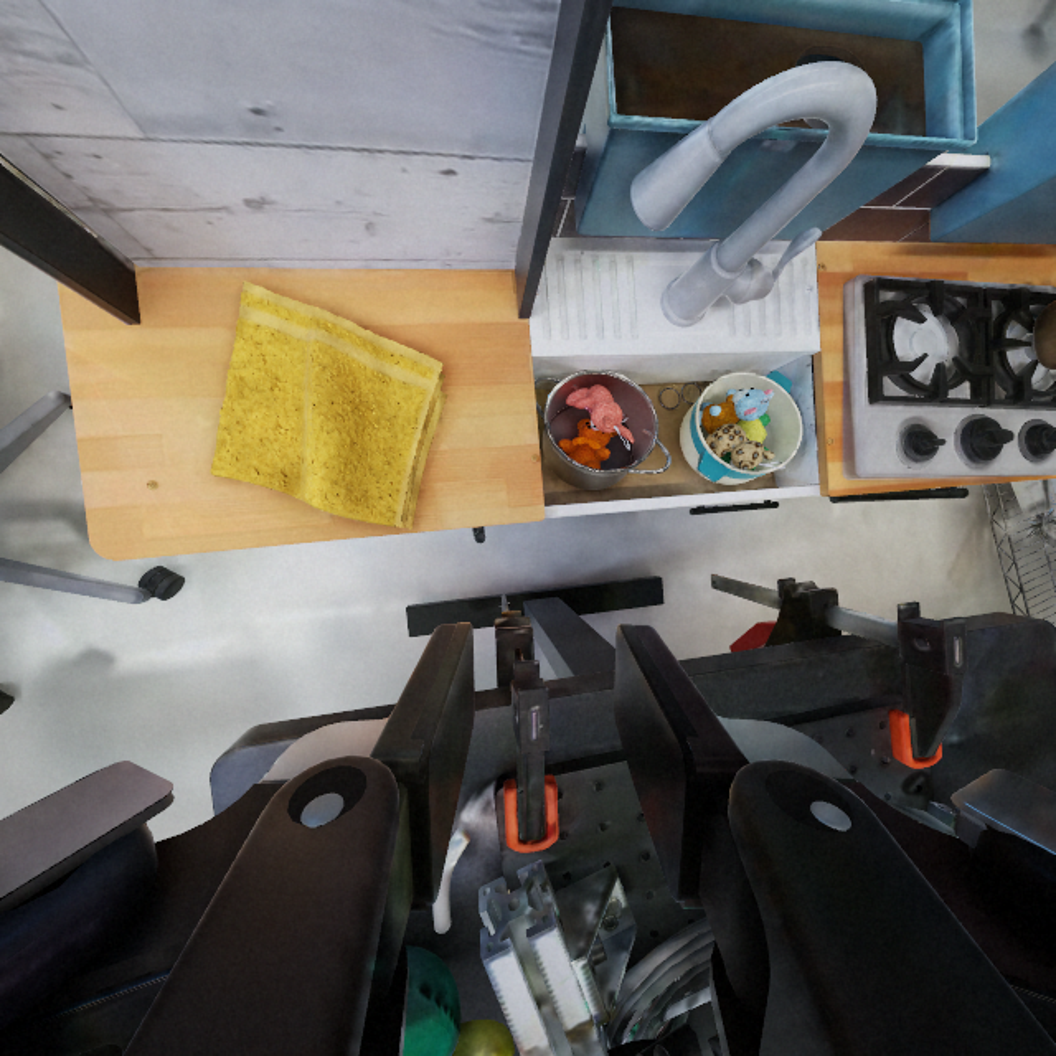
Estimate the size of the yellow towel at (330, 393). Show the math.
Physical span ≈ 16.2 cm
Endpoints: (302, 501), (349, 322)
Span in pixels = √((349 - 302)² + (501 - 322)²) = 185 px
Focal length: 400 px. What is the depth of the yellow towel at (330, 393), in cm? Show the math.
Depth = focal length × physical span / span in pixels = 400 × 16.2 / 185 = 35.0 cm
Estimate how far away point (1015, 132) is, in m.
0.34
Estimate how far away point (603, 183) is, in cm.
29.0
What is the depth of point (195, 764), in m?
0.89
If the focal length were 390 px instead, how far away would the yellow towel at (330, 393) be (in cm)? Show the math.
Depth = focal length × physical span / span in pixels = 390 × 16.2 / 185 = 34.2 cm
